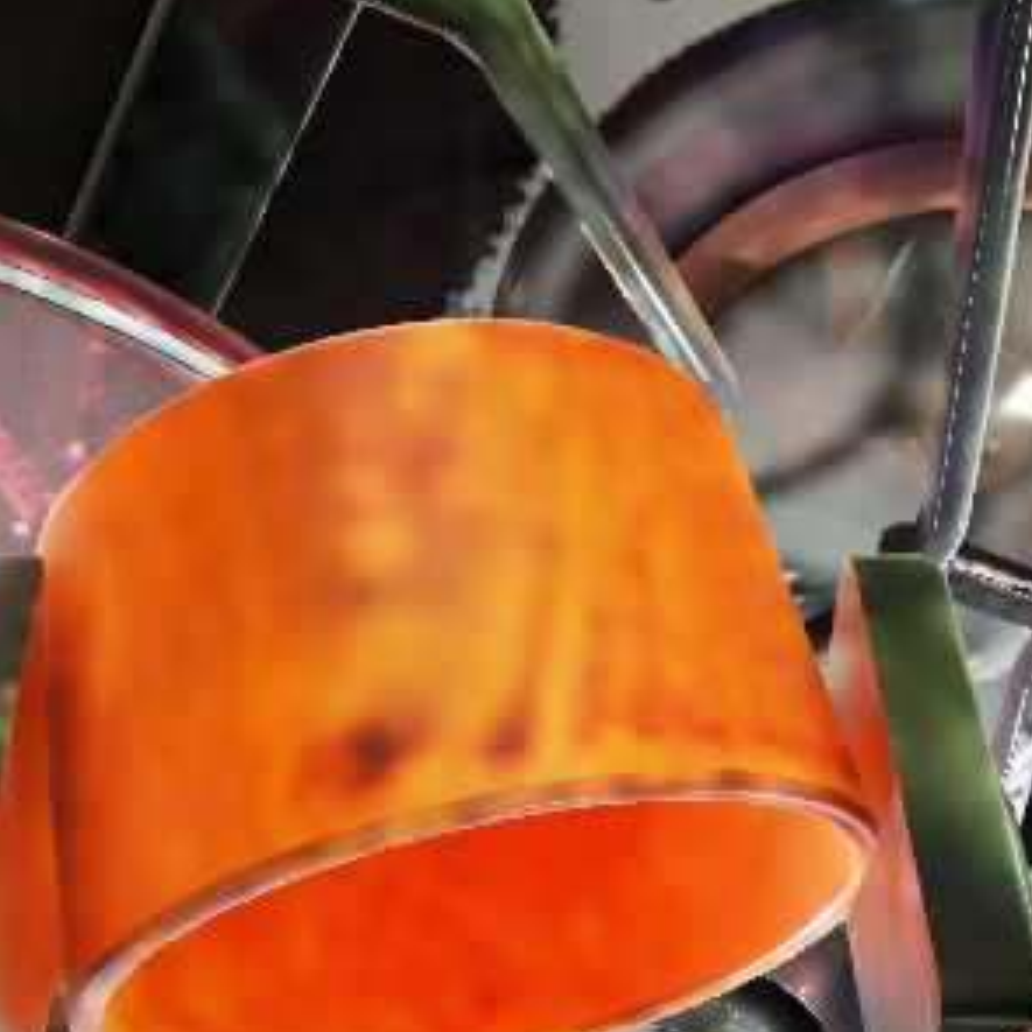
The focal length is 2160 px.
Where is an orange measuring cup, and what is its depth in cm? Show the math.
Position in the image: (435, 571)
Edges: (56, 888), (797, 611)
Size in pixels = sqrt((797 - 56)^2 + (888 - 611)^2) = 791 px
Real size: about 4.8 cm
Distance = focal length * real size / size in pixels = 2160 * 4.8 / 791 = 13.1 cm
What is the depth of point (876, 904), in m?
0.136
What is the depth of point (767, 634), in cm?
13.2
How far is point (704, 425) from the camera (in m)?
0.142
